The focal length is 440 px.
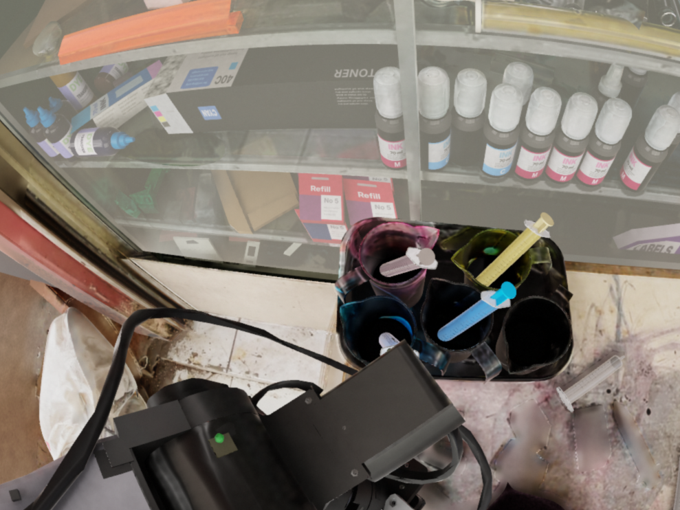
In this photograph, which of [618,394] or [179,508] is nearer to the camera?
[179,508]

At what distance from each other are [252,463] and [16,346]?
67.56 inches

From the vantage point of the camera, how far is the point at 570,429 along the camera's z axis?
0.372 m

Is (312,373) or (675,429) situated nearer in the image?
(675,429)

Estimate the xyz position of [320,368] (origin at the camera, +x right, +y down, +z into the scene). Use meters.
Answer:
(-0.050, 0.284, 1.072)

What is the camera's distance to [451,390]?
0.415 m

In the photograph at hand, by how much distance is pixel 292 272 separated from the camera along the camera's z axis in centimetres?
91.2

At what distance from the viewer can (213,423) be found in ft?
0.499

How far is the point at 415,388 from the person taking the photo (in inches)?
7.32

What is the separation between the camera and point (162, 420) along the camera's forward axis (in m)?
0.144

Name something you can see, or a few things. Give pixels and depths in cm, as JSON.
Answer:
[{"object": "blue syringe", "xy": [501, 297], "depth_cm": 33.7}, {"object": "yellow syringe", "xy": [516, 253], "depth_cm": 37.8}, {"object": "black cup", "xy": [532, 334], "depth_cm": 39.4}]

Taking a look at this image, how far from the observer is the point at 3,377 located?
1289mm

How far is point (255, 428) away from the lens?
0.164m

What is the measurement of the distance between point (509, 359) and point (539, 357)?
0.060 meters

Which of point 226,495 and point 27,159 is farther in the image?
point 27,159

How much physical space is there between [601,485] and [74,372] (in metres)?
1.001

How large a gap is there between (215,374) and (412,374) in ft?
3.592

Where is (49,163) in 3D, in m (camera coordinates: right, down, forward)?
(-0.493, -0.145, 0.613)
